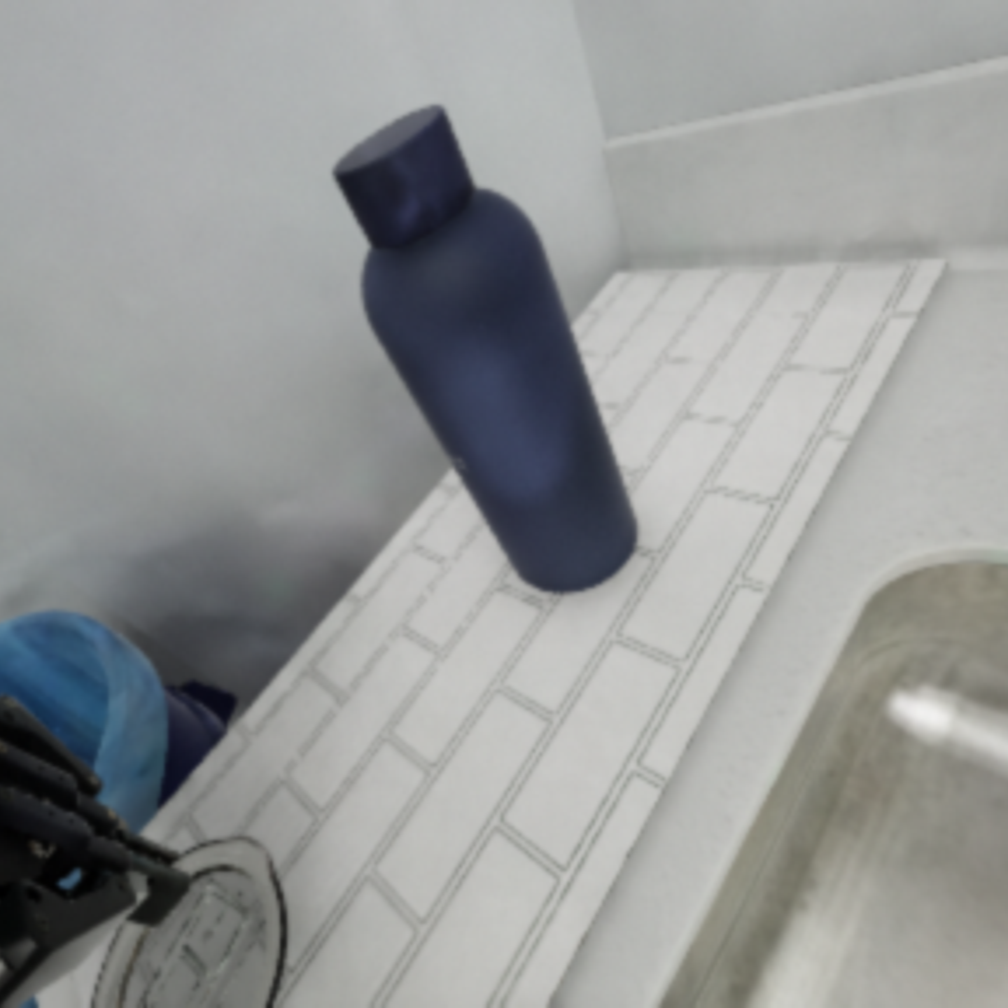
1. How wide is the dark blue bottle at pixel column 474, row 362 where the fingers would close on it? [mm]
68
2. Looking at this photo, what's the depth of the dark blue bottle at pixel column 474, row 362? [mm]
217
